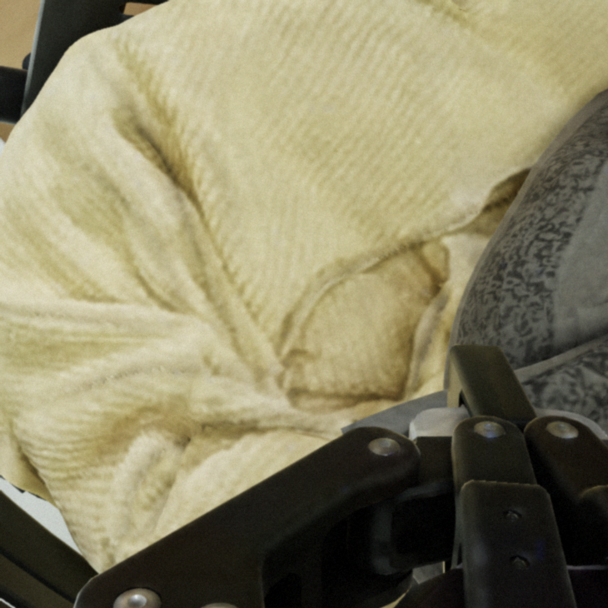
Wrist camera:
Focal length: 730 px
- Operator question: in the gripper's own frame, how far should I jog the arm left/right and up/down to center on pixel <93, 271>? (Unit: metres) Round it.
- It's 0.13 m left and 0.02 m down in the gripper's frame.
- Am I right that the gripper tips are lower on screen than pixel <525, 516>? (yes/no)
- No.
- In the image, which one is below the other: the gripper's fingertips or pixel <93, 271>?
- In the image, the gripper's fingertips are below pixel <93, 271>.
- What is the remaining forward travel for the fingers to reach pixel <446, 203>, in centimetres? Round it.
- About 17 cm.
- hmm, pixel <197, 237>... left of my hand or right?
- Easy: left.
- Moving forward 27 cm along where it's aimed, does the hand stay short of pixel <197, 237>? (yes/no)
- no
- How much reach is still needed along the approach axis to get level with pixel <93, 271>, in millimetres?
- Looks like 141 mm.
